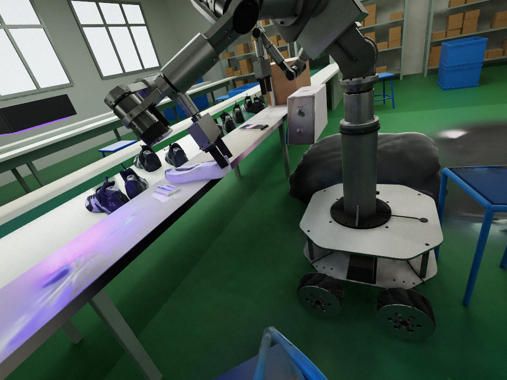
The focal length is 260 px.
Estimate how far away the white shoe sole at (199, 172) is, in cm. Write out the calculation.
True span ≈ 24.4 cm
Opposite edges: (167, 180), (230, 165)
Span in the image = √((230 − 167)² + (180 − 165)²) = 65 px
Depth = focal length × true span / span in the image = 260 × 24.4 / 65 = 97.6 cm
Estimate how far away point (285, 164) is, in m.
2.22
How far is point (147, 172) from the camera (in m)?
1.25
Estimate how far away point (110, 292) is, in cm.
146.9
